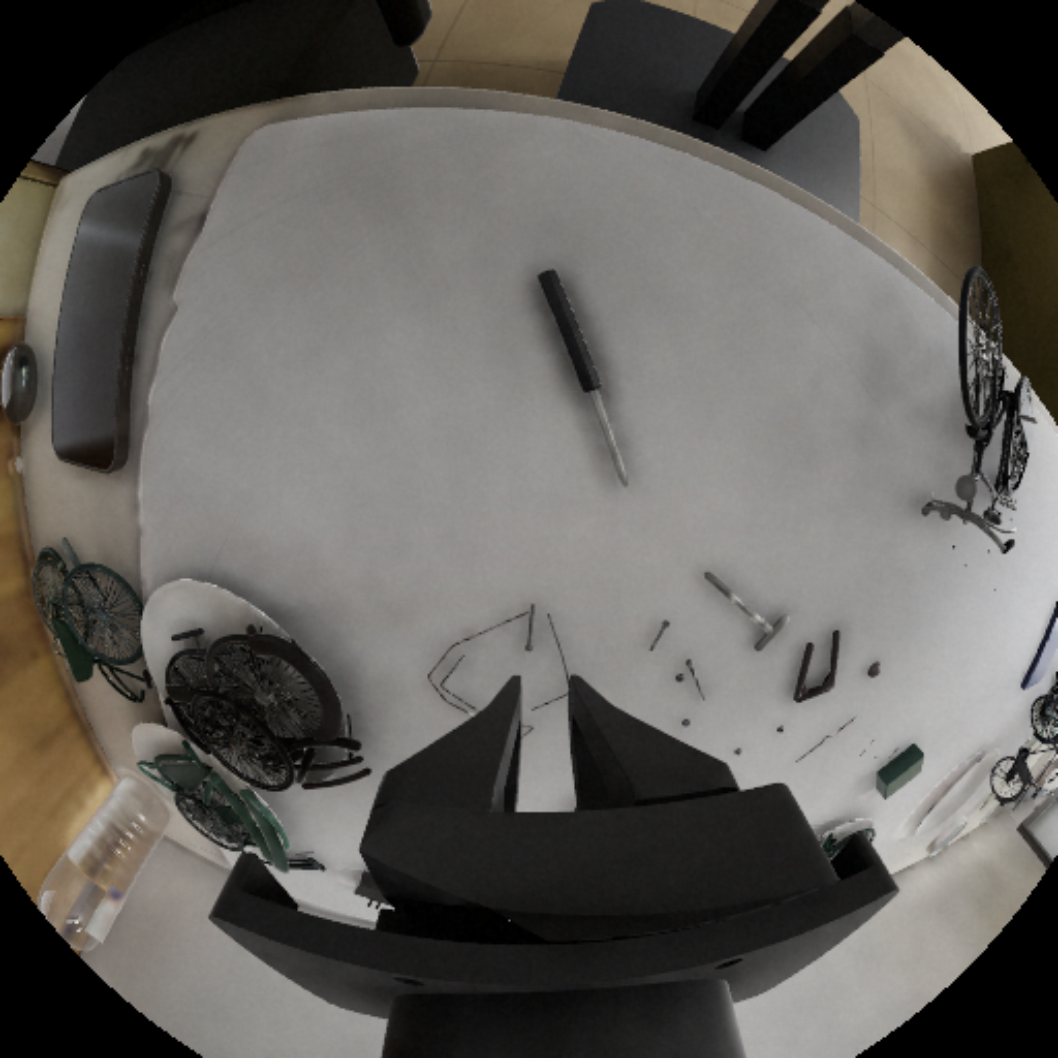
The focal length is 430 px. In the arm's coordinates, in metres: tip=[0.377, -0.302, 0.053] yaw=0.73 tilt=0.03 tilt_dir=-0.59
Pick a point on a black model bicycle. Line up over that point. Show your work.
Black model bicycle: at (947, 509)
Spot straight below the gripper: (541, 635)
Error right in the picture ~ 0.183 m
Error up in the picture ~ 0.062 m
Picture right, in the arm's axes = (cos(yaw), sin(yaw)) = (cos(0.73), sin(0.73)) = (0.745, 0.667)
Picture up, in the arm's axes = (-sin(yaw), cos(yaw)) = (-0.667, 0.745)
Move = error right * picture right + error up * picture up = 0.183 * (0.745, 0.667) + 0.062 * (-0.667, 0.745) = (0.095, 0.168) m
Target = tip + move = (0.377, -0.302) + (0.095, 0.168) = (0.472, -0.134) m
Length of the move = sqrt(0.095**2 + 0.168**2) = 0.193 m
Lined up before moving (within 0.02 m)? 0.193 >= 0.02, so no
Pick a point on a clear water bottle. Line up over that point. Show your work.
Clear water bottle: at (137, 811)
Spot straight below the gripper: (541, 635)
Error right in the picture ~ -0.346 m
Error up in the picture ~ -0.200 m
Picture right, in the arm's axes = (cos(yaw), sin(yaw)) = (cos(0.73), sin(0.73)) = (0.745, 0.667)
Picture up, in the arm's axes = (-sin(yaw), cos(yaw)) = (-0.667, 0.745)
Move = error right * picture right + error up * picture up = -0.346 * (0.745, 0.667) + (-0.200) * (-0.667, 0.745) = (-0.124, -0.380) m
Target = tip + move = (0.377, -0.302) + (-0.124, -0.380) = (0.253, -0.682) m
Length of the move = sqrt((-0.124)**2 + (-0.380)**2) = 0.400 m
Lined up before moving (within 0.02 m)? 0.400 >= 0.02, so no
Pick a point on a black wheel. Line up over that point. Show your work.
Black wheel: at (240, 747)
Spot straight below the gripper: (541, 635)
Error right in the picture ~ -0.148 m
Error up in the picture ~ -0.058 m
Picture right, in the arm's axes = (cos(yaw), sin(yaw)) = (cos(0.73), sin(0.73)) = (0.745, 0.667)
Picture up, in the arm's axes = (-sin(yaw), cos(yaw)) = (-0.667, 0.745)
Move = error right * picture right + error up * picture up = -0.148 * (0.745, 0.667) + (-0.058) * (-0.667, 0.745) = (-0.072, -0.142) m
Target = tip + move = (0.377, -0.302) + (-0.072, -0.142) = (0.305, -0.444) m
Length of the move = sqrt((-0.072)**2 + (-0.142)**2) = 0.159 m
Lined up before moving (within 0.02 m)? 0.159 >= 0.02, so no
